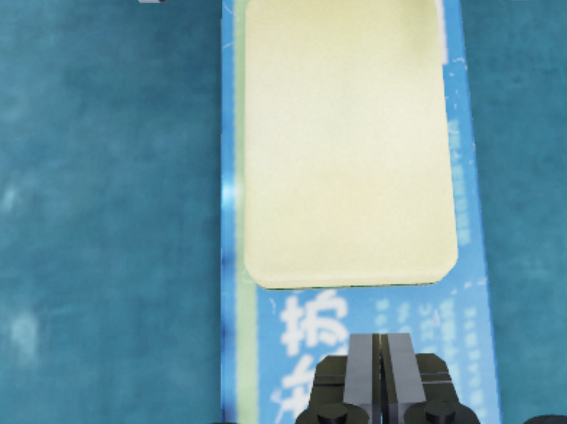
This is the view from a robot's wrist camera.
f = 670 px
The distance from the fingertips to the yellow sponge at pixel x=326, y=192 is 9.5 cm.
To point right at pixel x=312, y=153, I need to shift 2.2 cm to the left and 4.2 cm up.
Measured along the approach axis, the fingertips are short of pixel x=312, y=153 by 9.5 cm.
